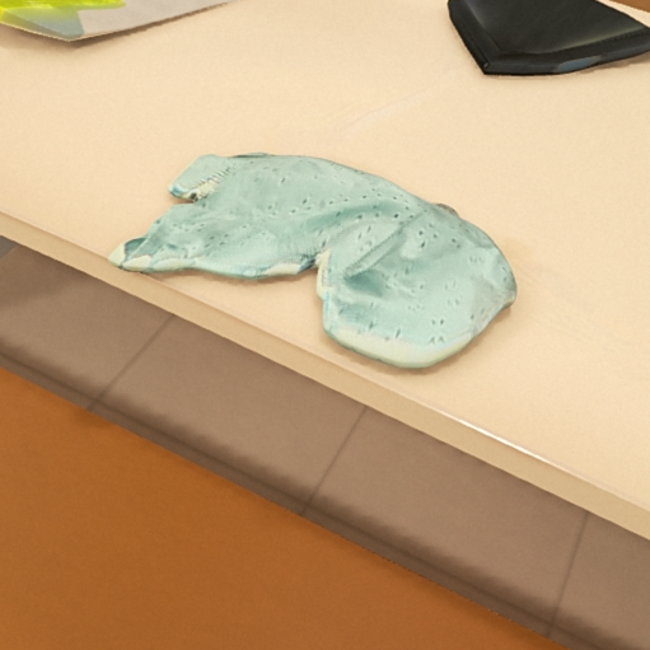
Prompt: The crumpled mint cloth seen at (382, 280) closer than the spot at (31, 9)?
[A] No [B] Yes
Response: B

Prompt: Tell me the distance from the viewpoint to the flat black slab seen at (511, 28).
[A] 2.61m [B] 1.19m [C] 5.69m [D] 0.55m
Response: B

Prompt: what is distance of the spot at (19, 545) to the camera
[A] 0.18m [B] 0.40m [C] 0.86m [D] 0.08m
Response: C

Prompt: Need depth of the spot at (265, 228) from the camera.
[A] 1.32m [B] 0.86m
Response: B

